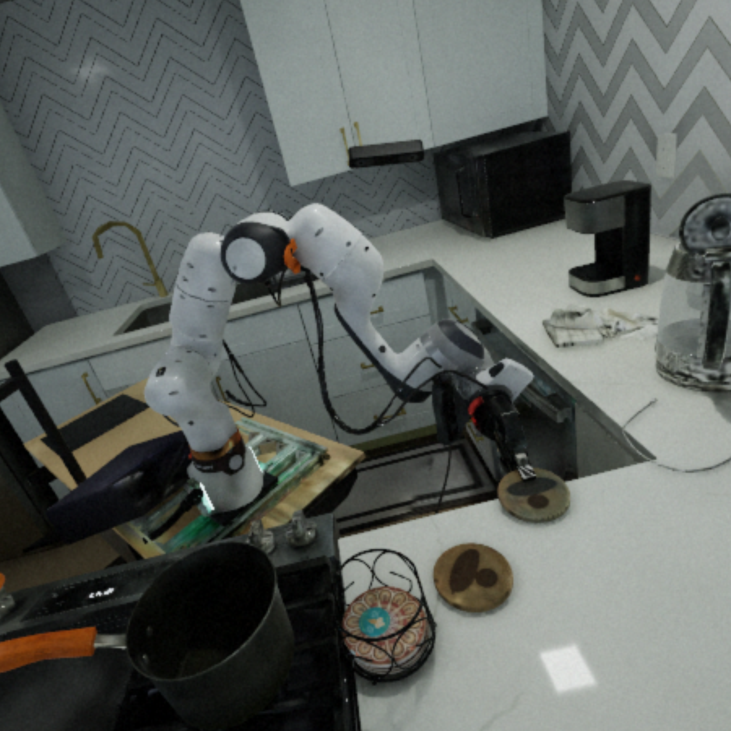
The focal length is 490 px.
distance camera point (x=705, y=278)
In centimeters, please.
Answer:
81.9
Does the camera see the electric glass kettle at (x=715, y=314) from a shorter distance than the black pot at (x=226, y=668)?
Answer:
Nope
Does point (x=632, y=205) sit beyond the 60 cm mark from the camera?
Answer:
Yep
